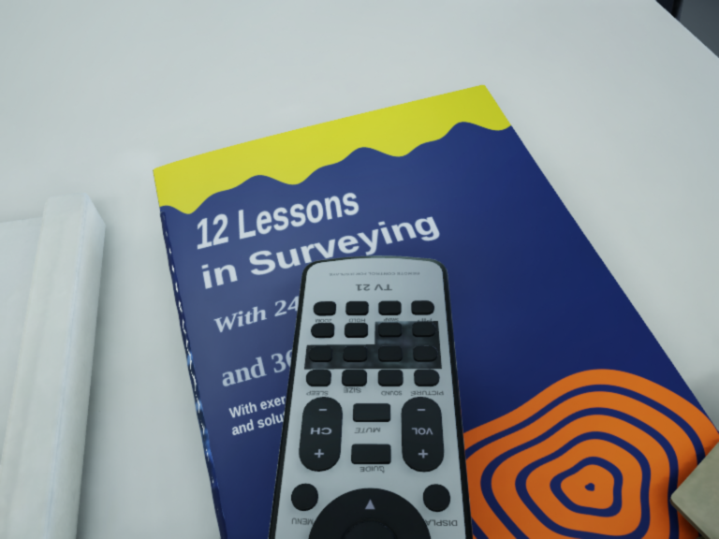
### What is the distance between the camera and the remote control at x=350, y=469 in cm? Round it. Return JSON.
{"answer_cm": 17}

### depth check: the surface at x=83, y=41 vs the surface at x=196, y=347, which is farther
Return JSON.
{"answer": "surface at x=83, y=41"}

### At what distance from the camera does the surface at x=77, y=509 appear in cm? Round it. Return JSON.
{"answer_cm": 28}

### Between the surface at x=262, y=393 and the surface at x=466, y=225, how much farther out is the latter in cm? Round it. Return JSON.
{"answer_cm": 4}

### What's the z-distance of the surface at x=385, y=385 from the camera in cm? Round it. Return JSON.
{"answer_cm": 18}

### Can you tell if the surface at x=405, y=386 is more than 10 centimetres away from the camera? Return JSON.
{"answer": true}

